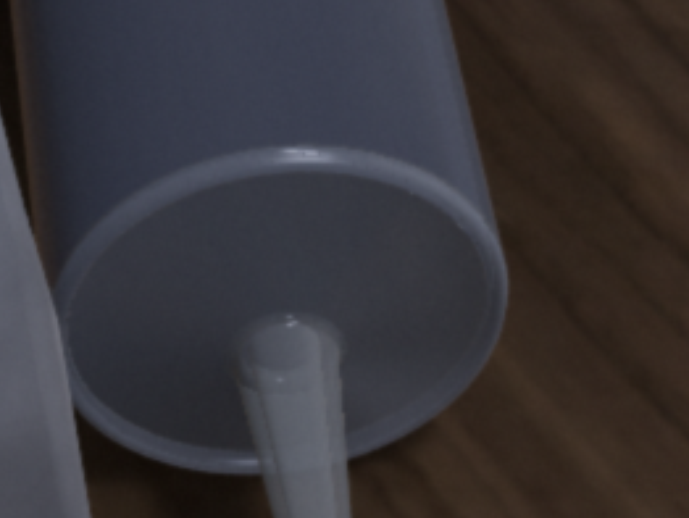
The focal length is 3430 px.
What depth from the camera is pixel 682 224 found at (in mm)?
390

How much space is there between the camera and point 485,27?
0.414 m

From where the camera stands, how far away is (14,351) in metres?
0.203

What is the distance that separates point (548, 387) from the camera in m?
0.372

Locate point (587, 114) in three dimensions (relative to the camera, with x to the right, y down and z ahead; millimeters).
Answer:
(29, -17, 403)

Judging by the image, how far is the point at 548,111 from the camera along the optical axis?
40.3 cm

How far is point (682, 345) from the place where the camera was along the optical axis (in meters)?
0.376

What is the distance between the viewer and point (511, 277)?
384mm

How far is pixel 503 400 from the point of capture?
37.1 centimetres

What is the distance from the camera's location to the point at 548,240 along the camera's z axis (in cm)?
38.8
